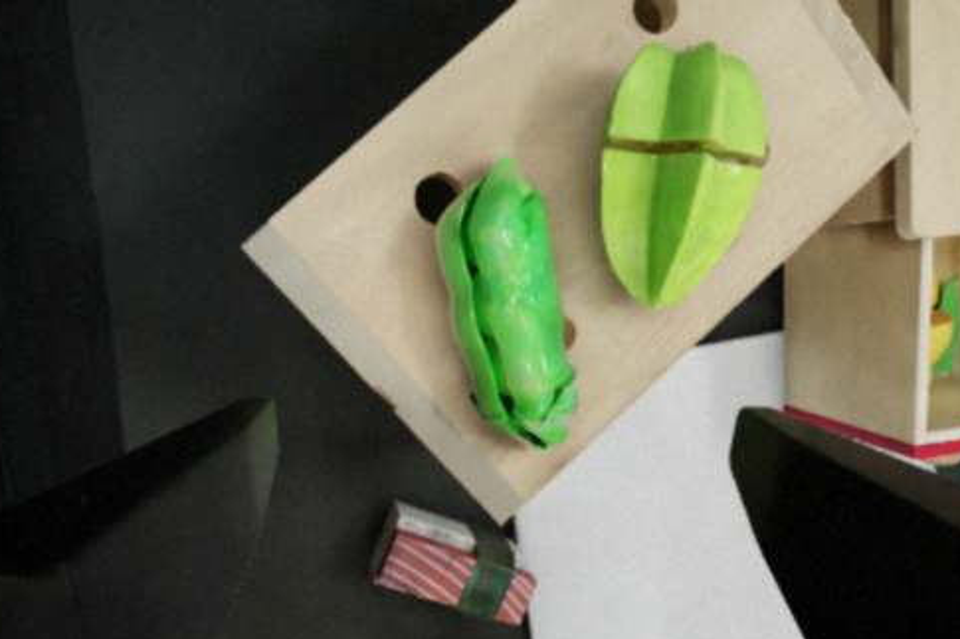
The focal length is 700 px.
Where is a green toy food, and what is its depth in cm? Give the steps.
Location: (679, 226)
Opposite edges: (602, 228), (736, 233)
Span in pixels = sqrt((736 - 602)**2 + (233 - 228)**2) = 134 px
Physical span ~ 4.0 cm
Depth = focal length * physical span / span in pixels = 700 * 4.0 / 134 = 20.9 cm
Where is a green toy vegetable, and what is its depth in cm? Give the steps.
Location: (519, 353)
Opposite edges: (494, 166), (543, 442)
Span in pixels = sqrt((543 - 494)**2 + (442 - 166)**2) = 280 px
Physical span ~ 8.5 cm
Depth = focal length * physical span / span in pixels = 700 * 8.5 / 280 = 21.2 cm
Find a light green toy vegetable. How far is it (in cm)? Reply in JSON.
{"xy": [675, 107], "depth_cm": 19.7}
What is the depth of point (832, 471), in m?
0.083
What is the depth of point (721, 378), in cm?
38.5
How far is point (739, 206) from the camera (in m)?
0.208
